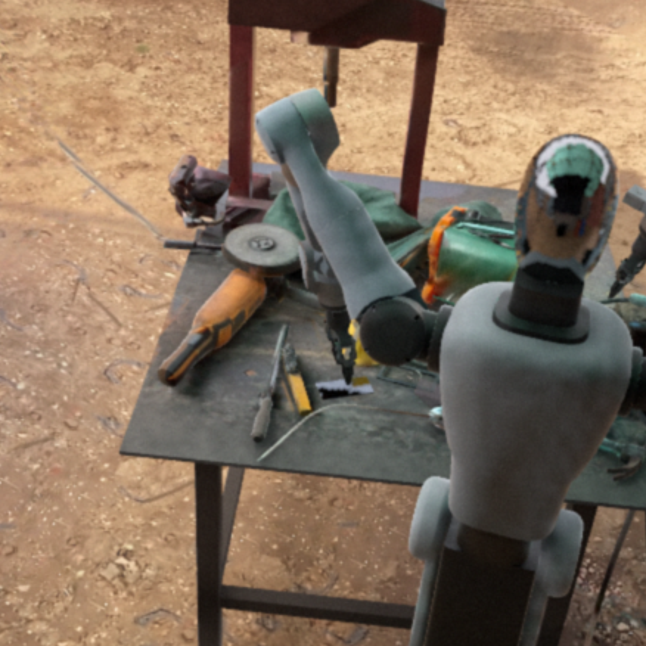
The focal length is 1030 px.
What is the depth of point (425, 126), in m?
2.377
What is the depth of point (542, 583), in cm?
167.1
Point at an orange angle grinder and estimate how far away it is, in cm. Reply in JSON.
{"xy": [249, 288], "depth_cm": 222.0}
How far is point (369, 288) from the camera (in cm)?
153.0
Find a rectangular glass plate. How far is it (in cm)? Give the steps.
Position in the image: (360, 388)
Edge pixels: (318, 391), (370, 384)
Span in pixels = √((370 - 318)² + (391 - 384)²) = 52 px
Actual span ≈ 10.8 cm
Depth = focal length × actual span / span in pixels = 1030 × 10.8 / 52 = 213.9 cm
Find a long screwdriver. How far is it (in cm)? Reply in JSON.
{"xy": [260, 418], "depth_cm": 196.3}
